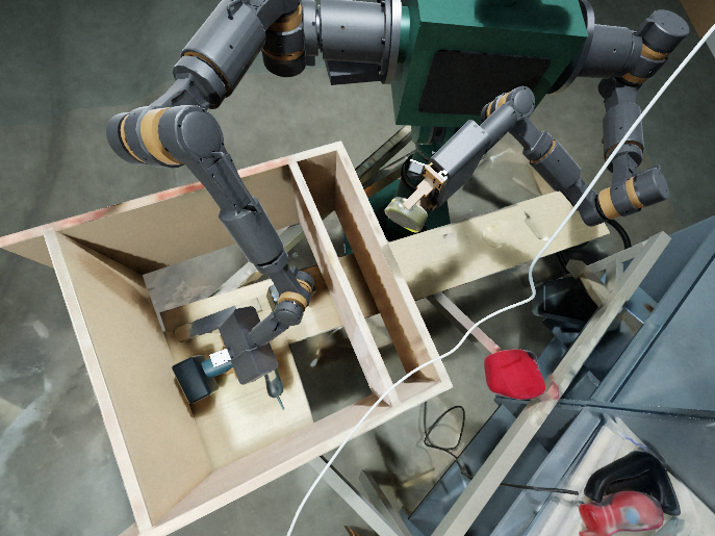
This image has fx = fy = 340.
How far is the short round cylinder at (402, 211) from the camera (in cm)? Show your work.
Physical span ≈ 6.5 cm
Edges: (388, 205), (424, 222)
Span in pixels = √((424 − 388)² + (222 − 205)²) = 40 px
Distance = focal length × physical span ÷ span in pixels = 340 × 6.5 ÷ 40 = 55.2 cm
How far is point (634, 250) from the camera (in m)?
1.255
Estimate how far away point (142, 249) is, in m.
0.735
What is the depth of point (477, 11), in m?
0.591
